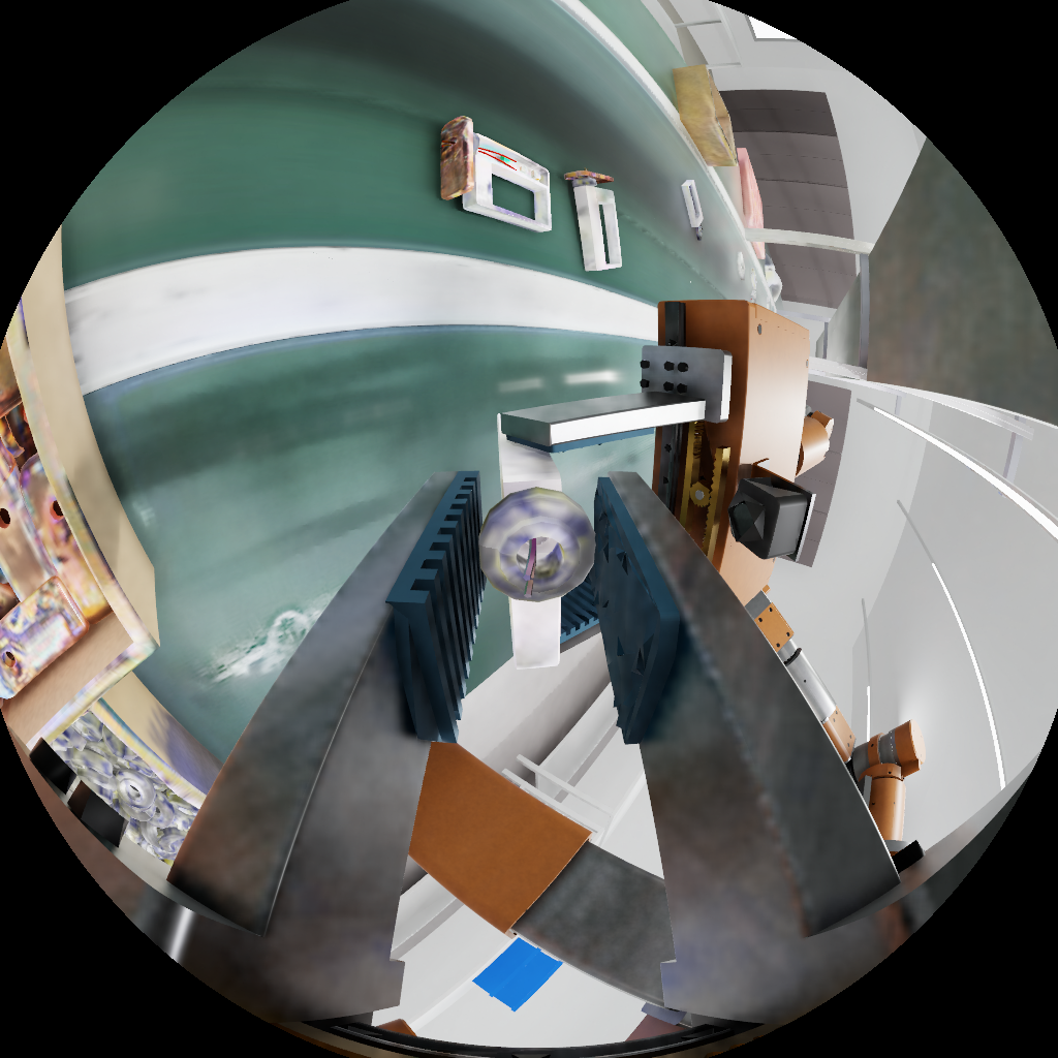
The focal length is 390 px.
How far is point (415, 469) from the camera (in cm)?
22.0
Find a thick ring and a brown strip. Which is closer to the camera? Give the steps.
Thick ring: at (534, 510), depth ≈ 6.6 cm
Brown strip: at (462, 165), depth ≈ 15.3 cm
Comparison: 6.6 < 15.3
Closer to the camera: thick ring
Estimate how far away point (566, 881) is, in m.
0.251
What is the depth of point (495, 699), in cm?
180.8
